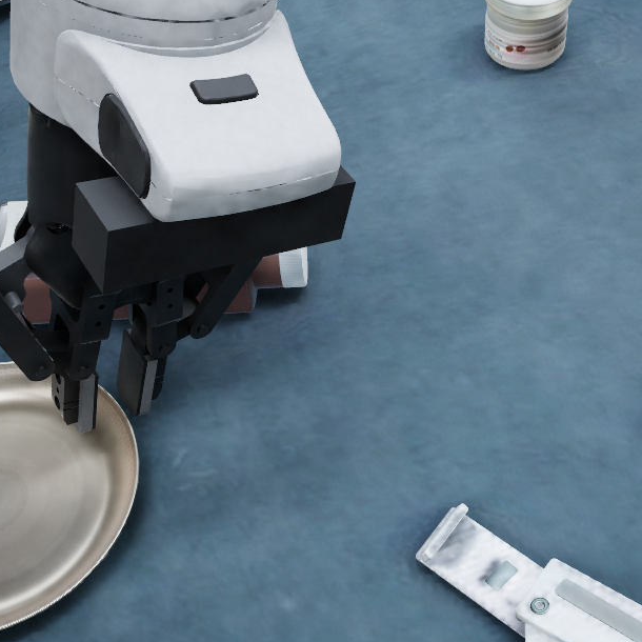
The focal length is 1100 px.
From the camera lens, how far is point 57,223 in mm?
408

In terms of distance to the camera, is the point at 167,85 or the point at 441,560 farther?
the point at 441,560

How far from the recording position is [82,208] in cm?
34.3

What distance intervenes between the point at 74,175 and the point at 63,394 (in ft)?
0.418

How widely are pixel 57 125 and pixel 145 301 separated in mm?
105

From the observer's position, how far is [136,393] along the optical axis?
1.641 ft

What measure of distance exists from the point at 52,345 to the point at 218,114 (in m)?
0.164

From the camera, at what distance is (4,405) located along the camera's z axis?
53.5 centimetres

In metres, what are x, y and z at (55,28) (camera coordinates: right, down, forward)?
(-0.083, -0.091, 0.343)

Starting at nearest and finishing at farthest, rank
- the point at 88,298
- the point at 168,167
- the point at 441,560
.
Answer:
the point at 168,167, the point at 88,298, the point at 441,560

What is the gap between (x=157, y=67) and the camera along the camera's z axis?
13.30 inches

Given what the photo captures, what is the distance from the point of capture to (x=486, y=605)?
1.468ft

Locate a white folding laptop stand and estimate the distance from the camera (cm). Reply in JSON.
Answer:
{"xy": [598, 630], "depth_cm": 41.8}

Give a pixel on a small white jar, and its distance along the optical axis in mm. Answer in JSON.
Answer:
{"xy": [501, 38], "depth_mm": 651}

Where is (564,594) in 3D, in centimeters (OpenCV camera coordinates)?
(9.5, 10.7, 43.2)

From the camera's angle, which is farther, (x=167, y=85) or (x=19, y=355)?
(x=19, y=355)

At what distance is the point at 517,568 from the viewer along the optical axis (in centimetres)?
45.6

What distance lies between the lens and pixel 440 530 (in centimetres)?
46.1

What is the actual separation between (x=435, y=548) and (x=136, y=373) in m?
0.153
